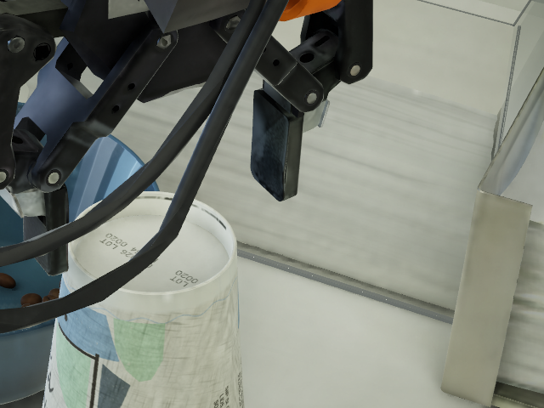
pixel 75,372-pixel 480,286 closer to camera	Pixel 75,372
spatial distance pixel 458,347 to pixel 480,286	4cm
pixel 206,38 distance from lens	57cm
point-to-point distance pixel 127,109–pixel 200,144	14cm
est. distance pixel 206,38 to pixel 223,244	9cm
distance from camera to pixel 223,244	63cm
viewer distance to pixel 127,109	56cm
